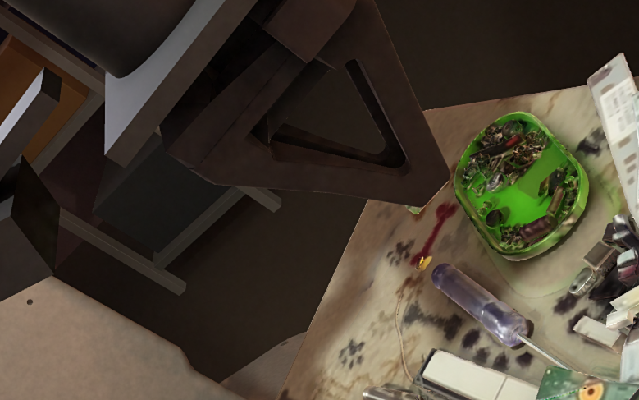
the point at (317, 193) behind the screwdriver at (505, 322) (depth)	74.0 in
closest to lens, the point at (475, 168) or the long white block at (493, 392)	The long white block at (493, 392)
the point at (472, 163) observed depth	14.4 in
